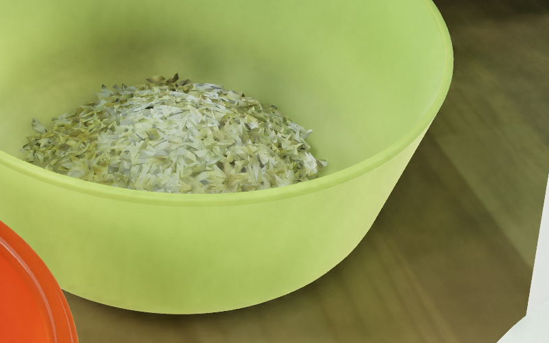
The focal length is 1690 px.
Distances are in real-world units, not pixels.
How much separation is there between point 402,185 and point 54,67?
90 millimetres

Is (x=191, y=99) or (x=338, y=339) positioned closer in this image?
(x=338, y=339)

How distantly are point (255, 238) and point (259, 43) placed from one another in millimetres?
98

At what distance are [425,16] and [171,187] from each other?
0.229 feet

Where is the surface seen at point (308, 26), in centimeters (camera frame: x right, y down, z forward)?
(0.8, -3.6, 41.4)

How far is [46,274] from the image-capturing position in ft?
0.963

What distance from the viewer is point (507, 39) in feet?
1.519

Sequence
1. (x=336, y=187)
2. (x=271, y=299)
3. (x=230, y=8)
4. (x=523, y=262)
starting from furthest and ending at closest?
1. (x=230, y=8)
2. (x=523, y=262)
3. (x=271, y=299)
4. (x=336, y=187)

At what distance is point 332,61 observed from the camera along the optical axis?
41.1 cm

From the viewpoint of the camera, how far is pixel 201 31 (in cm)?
42.4

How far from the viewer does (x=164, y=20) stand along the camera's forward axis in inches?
16.63

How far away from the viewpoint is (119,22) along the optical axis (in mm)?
420

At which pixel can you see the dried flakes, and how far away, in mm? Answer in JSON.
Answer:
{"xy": [168, 105], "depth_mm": 401}

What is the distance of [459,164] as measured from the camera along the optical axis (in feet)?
1.364

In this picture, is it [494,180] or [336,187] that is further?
[494,180]

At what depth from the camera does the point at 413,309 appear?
14.66 inches

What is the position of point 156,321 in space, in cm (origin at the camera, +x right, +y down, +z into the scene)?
(-2.5, 3.2, 36.3)

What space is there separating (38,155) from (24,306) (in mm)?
106
